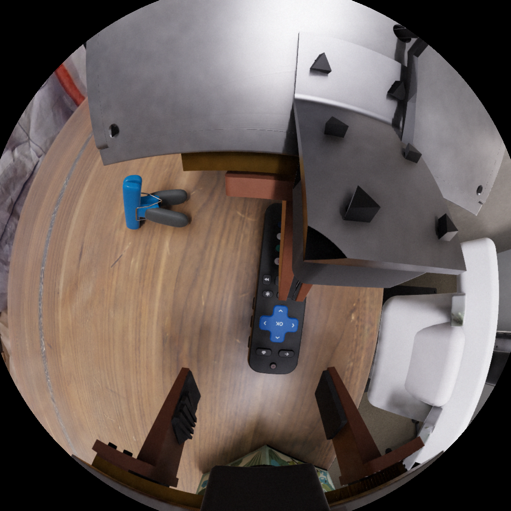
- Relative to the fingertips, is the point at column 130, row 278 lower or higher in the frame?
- Higher
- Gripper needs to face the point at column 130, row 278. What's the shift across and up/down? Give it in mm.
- 127 mm left; 33 mm up
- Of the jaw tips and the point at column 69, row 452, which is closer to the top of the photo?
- The jaw tips
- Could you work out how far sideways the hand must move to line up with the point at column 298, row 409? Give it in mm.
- 39 mm right
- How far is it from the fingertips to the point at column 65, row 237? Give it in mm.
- Roughly 306 mm
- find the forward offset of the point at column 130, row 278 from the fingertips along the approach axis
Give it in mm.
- Roughly 81 mm
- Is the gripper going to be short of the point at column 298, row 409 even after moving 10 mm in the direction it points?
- Yep
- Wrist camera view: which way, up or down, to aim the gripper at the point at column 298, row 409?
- Down
